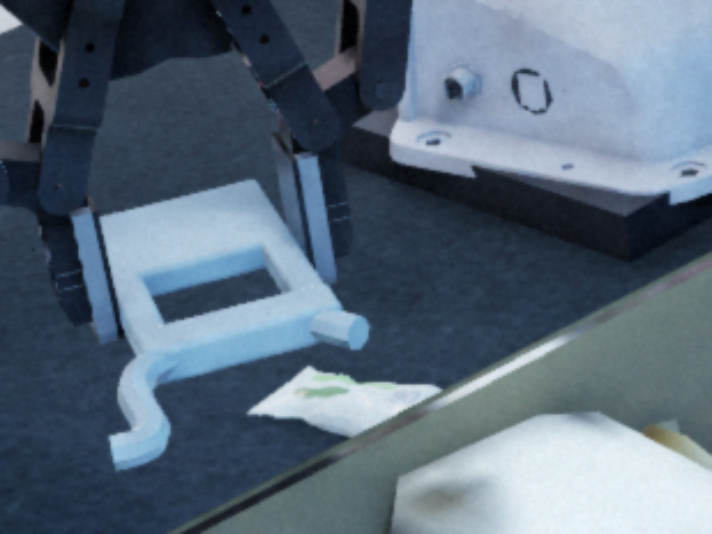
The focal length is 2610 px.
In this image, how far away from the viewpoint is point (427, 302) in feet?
3.784

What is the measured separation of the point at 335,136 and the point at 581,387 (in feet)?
0.423

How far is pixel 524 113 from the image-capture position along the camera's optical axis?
1.216 metres

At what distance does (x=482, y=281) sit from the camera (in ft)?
3.817

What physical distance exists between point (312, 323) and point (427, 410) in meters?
0.085

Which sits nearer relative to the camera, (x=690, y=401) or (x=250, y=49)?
(x=250, y=49)

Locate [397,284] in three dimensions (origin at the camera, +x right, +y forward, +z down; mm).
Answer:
(19, 1173, 8)

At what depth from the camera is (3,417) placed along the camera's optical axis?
1.116 metres

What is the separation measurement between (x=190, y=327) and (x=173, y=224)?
6.6 cm

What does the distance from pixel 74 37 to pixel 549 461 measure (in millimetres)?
184

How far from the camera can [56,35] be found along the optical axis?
0.623 metres

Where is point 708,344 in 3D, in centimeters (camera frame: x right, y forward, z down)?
(10.3, 76.4, 2.3)

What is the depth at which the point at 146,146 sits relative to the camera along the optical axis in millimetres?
1350

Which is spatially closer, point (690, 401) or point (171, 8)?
point (171, 8)

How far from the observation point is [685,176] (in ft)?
3.857

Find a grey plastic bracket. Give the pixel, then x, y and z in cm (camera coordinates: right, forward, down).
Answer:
(141,258), at (-5.6, 67.6, -0.2)

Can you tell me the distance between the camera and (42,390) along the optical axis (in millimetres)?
1132
